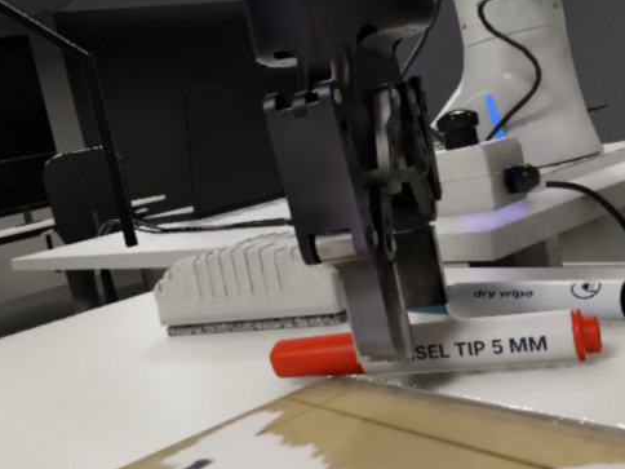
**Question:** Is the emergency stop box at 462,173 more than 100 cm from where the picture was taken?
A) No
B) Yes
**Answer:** A

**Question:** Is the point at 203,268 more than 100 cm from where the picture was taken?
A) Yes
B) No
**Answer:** B

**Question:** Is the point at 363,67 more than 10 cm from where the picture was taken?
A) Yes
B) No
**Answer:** A

